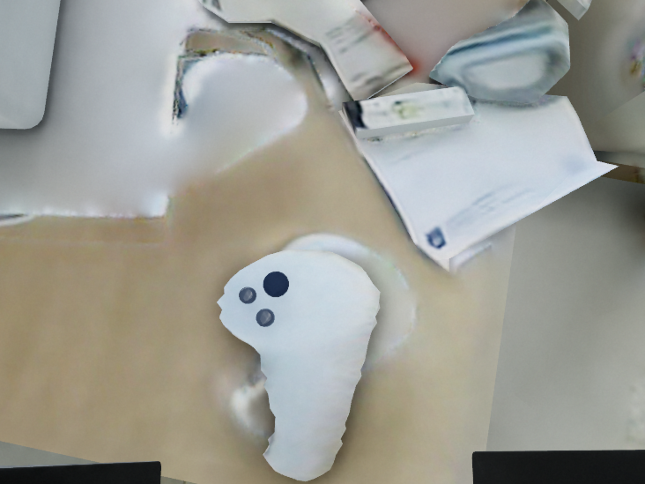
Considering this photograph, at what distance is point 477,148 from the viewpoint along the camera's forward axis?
0.25 meters

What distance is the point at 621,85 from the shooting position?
22.96 inches

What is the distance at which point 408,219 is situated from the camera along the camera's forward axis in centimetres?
24.0

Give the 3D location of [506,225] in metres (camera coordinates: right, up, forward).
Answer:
(0.119, 0.010, 0.237)

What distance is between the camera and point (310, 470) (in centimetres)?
19.6

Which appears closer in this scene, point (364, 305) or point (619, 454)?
point (619, 454)

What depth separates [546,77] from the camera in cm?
24.9

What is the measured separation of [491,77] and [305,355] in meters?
0.22

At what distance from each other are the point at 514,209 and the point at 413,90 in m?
0.10

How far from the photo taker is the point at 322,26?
25.7cm

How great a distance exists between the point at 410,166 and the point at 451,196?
0.110 ft

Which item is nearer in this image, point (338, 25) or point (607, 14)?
point (338, 25)

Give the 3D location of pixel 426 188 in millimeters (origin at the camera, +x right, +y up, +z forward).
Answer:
(68, 34, 242)

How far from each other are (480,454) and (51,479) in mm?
97

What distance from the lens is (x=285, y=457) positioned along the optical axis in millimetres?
192

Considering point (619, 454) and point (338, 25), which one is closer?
point (619, 454)

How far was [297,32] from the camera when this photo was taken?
0.26 meters
